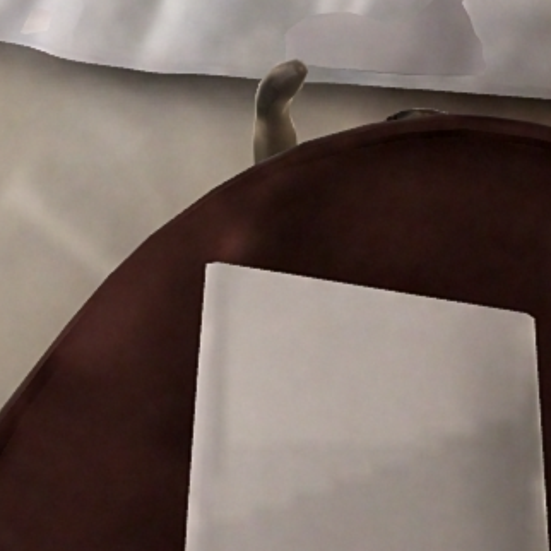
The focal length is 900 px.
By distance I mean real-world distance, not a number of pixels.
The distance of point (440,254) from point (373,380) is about 8.6 cm.
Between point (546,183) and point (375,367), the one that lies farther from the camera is point (546,183).
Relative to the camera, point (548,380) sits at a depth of 15.3 cm.
